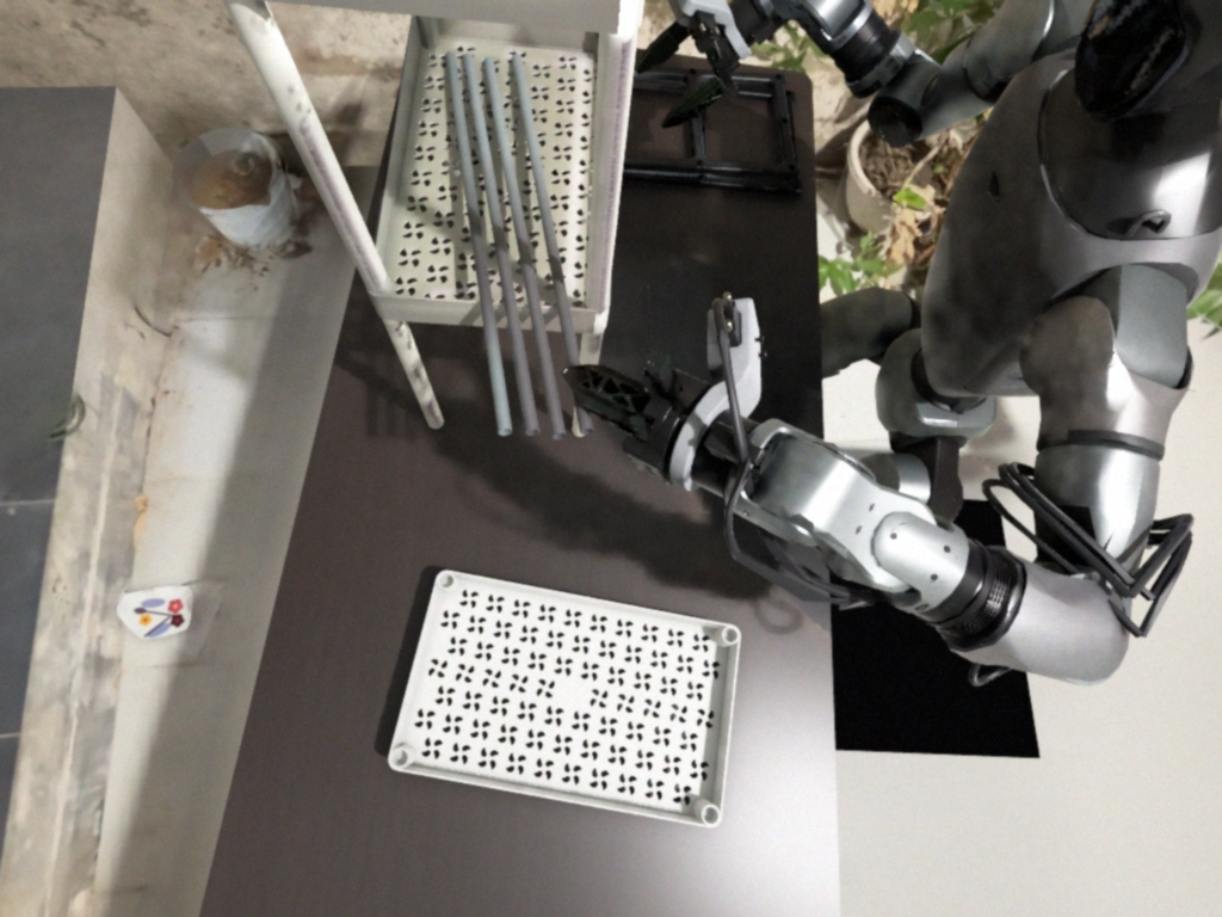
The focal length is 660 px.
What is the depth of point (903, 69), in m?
0.689
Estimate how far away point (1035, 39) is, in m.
0.510
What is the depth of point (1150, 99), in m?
0.362
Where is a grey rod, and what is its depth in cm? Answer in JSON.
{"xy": [518, 71], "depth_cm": 58.8}
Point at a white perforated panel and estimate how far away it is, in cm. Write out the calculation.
Location: (411, 746)
Edge pixels: (411, 668), (731, 727)
Span in the image = √((731 - 411)² + (727 - 668)²) = 325 px
Real span ≈ 31.6 cm
Distance = focal length · real span / span in the image = 660 · 31.6 / 325 = 64.2 cm
